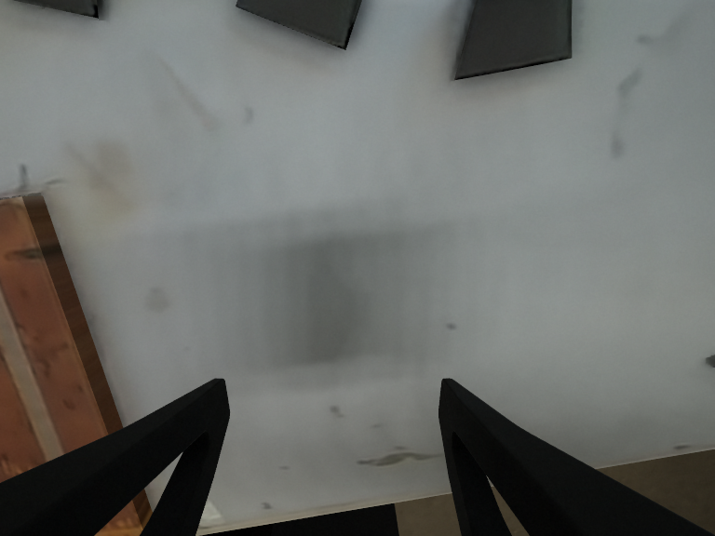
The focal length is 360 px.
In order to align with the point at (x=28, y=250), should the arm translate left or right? Left.
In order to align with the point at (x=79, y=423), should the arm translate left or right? Left.
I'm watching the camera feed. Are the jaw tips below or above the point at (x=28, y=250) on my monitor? Below.
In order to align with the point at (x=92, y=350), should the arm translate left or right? Left.
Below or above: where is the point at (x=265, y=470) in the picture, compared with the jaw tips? Below.
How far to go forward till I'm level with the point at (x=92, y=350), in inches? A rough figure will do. 2 inches.
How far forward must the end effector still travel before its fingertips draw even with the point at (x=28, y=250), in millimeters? 53 millimeters.
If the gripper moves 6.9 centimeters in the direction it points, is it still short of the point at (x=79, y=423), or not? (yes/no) No.
